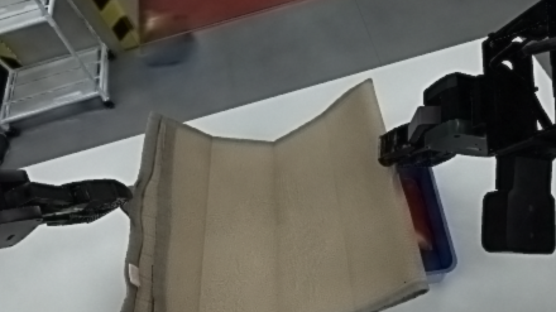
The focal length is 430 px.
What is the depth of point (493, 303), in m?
0.648
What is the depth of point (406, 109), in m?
0.852
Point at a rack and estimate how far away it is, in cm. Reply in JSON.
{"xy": [78, 61], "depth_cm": 198.5}
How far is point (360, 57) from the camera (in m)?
2.086
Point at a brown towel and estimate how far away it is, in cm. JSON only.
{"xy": [302, 234], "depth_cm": 60.2}
